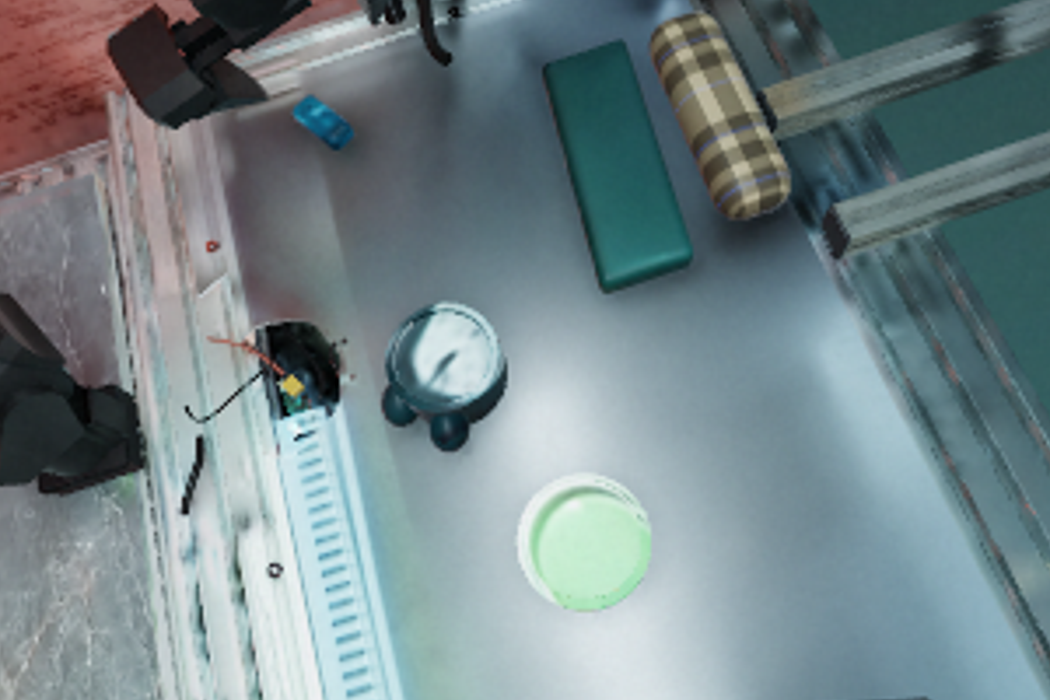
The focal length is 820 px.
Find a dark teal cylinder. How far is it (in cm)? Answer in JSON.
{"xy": [453, 390], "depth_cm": 53.1}
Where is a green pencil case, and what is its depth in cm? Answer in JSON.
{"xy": [600, 169], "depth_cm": 60.0}
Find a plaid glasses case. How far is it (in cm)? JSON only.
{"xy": [684, 43], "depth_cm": 60.8}
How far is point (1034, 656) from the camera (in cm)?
48.4
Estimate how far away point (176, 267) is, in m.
0.643
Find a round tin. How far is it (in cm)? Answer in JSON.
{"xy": [568, 551], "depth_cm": 49.9}
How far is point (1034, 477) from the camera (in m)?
0.519
